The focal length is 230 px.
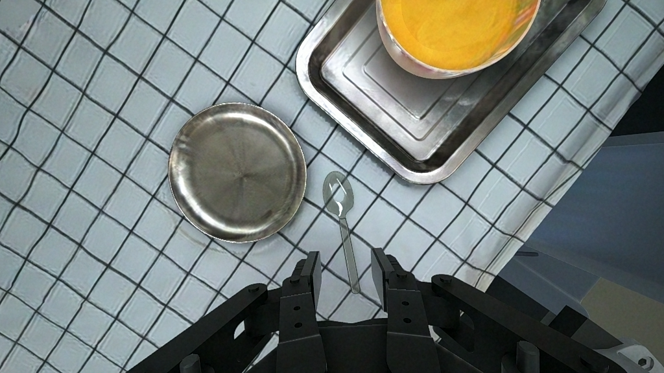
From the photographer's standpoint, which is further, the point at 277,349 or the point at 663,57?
the point at 663,57

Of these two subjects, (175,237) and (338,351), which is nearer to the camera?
(338,351)

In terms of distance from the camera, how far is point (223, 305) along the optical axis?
95 mm

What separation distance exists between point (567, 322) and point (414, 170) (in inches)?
8.98

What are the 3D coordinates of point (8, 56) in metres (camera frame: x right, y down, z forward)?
(-0.325, -0.131, 0.231)

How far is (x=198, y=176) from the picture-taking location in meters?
0.237

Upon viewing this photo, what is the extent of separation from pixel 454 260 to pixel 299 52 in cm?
25.7

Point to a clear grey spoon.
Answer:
[331,179]

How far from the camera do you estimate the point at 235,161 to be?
23.5 centimetres

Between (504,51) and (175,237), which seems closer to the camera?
(504,51)

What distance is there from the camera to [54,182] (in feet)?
0.797

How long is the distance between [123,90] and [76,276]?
0.209 meters

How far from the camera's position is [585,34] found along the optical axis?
0.714ft

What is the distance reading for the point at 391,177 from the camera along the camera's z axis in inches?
9.22

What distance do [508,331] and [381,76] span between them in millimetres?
216

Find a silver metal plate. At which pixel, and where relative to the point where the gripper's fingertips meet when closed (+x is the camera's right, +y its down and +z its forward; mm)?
[251,159], offset (-92, -80, 84)

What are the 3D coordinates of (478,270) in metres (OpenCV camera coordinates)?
(0.155, 0.089, 0.242)

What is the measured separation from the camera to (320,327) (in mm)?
81

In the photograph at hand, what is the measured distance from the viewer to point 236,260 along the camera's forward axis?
245 millimetres
